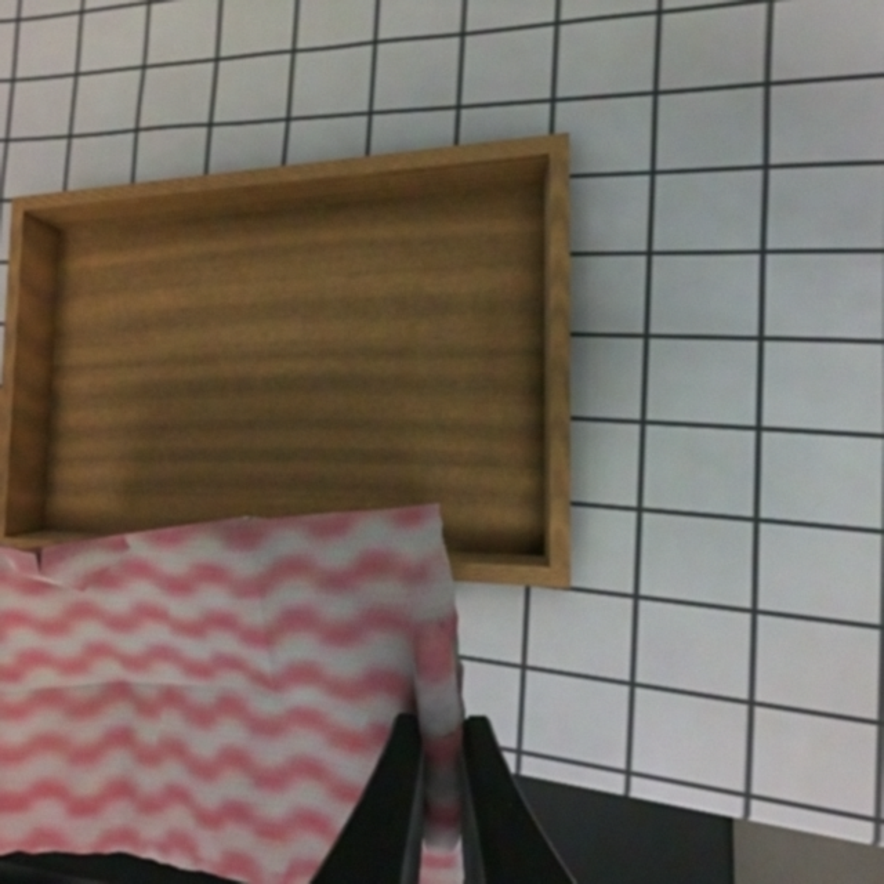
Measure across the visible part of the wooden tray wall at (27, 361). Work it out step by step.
Real size ≈ 17.3 cm
Endpoints: (18, 534), (35, 217)
Size in pixels = √((35 − 18)² + (534 − 217)²) = 317 px
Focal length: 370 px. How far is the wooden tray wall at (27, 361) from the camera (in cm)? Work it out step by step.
Distance = focal length × real size / size in pixels = 370 × 17.3 / 317 = 20.2 cm
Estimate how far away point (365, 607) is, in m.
0.094
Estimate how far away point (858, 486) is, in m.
0.156
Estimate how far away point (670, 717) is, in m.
0.163
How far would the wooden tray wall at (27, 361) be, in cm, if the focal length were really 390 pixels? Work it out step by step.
Distance = focal length × real size / size in pixels = 390 × 17.3 / 317 = 21.3 cm
